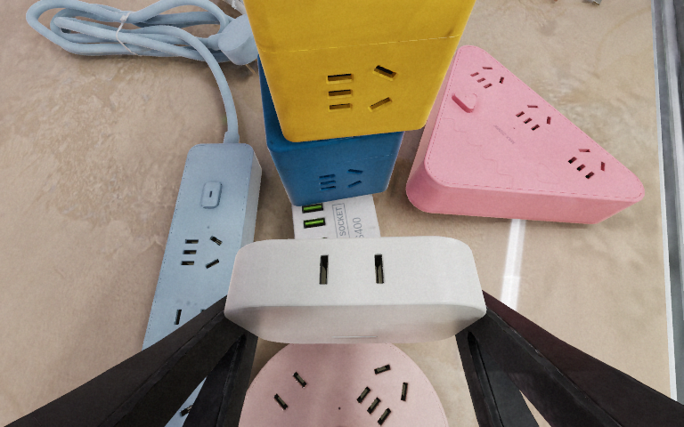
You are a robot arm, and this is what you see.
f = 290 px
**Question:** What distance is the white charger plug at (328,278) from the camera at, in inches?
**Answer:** 2.6in

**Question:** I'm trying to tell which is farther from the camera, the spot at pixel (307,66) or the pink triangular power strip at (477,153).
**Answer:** the pink triangular power strip at (477,153)

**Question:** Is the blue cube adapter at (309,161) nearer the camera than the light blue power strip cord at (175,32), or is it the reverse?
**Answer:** the blue cube adapter

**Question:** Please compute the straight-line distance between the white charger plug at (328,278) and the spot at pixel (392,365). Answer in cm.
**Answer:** 10.1cm

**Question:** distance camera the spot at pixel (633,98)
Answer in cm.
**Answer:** 23.5cm

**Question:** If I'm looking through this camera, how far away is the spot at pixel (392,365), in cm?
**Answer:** 14.3cm

